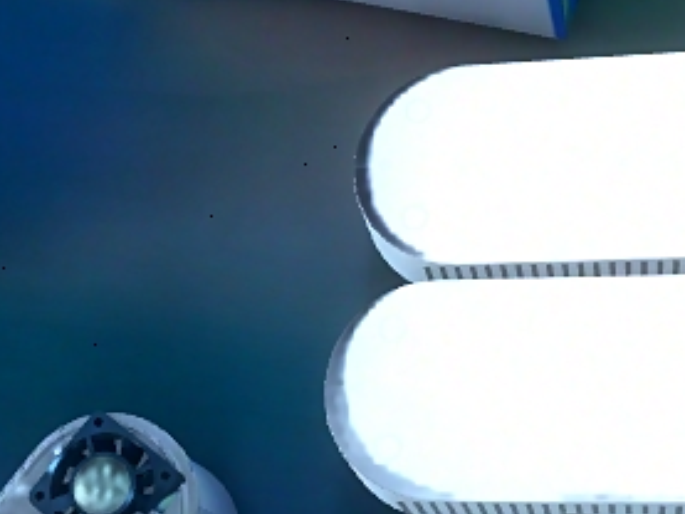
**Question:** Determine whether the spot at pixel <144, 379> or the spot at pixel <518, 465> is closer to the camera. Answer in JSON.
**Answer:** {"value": "spot at pixel <518, 465>"}

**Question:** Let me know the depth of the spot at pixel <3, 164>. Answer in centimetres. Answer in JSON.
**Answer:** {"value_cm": 59.2}

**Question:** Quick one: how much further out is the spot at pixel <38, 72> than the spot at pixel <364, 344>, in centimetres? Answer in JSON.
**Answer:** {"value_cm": 16.7}

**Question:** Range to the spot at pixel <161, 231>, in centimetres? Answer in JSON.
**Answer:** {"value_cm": 56.6}

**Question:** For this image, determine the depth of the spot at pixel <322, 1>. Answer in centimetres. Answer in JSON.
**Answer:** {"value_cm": 58.9}

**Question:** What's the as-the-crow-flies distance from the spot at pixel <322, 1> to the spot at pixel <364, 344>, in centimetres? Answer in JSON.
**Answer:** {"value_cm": 20.2}

